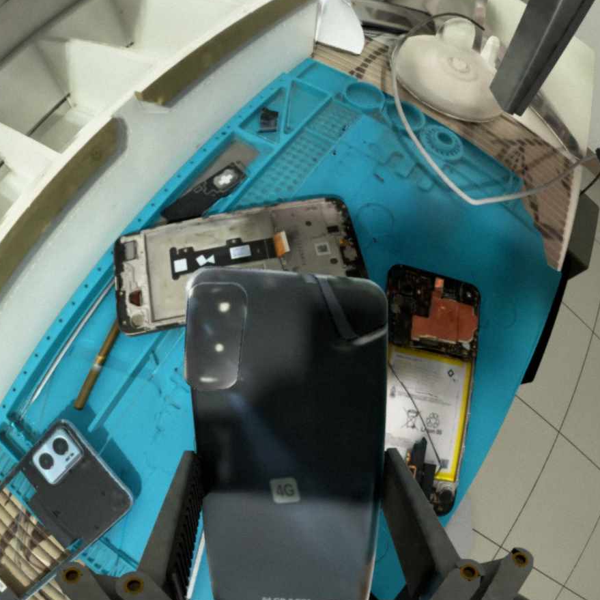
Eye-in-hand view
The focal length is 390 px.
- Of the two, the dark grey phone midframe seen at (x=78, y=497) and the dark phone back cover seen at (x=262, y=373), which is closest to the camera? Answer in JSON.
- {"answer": "dark phone back cover"}
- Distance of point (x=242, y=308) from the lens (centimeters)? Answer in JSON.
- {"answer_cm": 14.2}
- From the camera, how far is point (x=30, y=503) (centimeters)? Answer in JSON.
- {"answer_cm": 18.0}
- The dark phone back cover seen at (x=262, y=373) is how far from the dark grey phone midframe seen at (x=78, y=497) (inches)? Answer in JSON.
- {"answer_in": 6.2}
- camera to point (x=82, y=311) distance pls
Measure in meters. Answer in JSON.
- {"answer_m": 0.237}
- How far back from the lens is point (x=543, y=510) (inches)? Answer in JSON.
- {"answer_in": 35.5}
